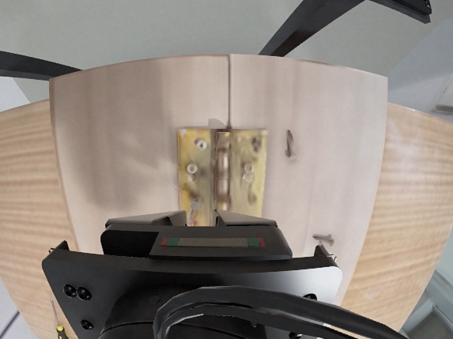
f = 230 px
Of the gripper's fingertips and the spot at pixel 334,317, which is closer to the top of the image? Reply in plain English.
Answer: The gripper's fingertips are closer to the top edge than the spot at pixel 334,317.
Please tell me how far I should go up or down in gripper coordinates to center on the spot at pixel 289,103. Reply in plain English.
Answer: Move 86 millimeters up.
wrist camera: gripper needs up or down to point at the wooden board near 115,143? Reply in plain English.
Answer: Needs to go up.
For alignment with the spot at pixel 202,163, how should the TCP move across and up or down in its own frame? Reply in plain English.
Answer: Shift 1 millimeter left and 33 millimeters up.
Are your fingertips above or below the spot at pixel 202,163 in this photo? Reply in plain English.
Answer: In the photo, the fingertips are below the spot at pixel 202,163.
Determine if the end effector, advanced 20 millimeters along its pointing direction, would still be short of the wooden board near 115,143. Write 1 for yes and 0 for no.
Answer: 1
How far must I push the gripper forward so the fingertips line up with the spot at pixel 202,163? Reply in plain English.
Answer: Roughly 43 millimeters ahead of the tips.
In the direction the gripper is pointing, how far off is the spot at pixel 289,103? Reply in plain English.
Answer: That'd be 47 millimeters.
